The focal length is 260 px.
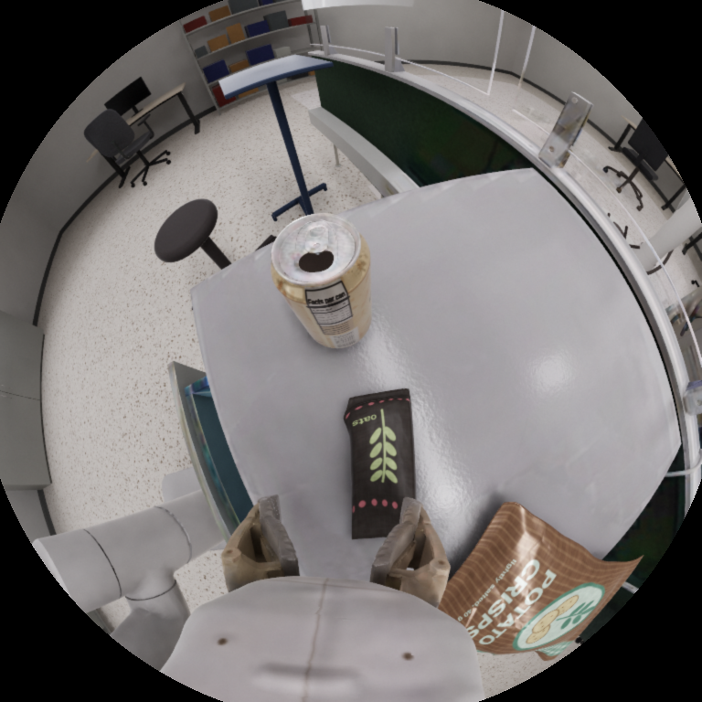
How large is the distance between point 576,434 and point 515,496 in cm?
10.4

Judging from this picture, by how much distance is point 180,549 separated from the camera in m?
0.333

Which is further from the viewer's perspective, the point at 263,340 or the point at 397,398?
the point at 263,340

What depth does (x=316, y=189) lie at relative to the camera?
4.387 feet

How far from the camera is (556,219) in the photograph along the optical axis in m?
0.279

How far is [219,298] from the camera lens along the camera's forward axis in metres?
0.282

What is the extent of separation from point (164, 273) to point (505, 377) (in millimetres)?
1898

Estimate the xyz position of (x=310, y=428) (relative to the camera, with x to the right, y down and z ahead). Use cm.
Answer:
(-3.9, 7.3, 23.5)

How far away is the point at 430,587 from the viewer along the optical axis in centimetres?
6.8

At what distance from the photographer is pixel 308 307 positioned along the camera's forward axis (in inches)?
6.08

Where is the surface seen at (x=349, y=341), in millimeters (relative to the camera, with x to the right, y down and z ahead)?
(-1, -9, 229)

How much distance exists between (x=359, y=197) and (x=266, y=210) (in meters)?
0.591

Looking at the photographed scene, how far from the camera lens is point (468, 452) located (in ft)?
0.708

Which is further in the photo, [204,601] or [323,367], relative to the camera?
[204,601]

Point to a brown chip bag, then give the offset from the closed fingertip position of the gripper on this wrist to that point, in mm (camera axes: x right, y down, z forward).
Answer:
(526,579), offset (162, 86, -42)

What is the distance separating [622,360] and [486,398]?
0.819 ft

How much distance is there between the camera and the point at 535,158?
306 mm

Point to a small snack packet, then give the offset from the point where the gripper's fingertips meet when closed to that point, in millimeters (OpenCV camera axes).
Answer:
(388, 473), offset (40, -9, 36)

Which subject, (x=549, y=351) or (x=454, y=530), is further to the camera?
(x=549, y=351)

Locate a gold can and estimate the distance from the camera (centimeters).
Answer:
(332, 311), 16.1 centimeters
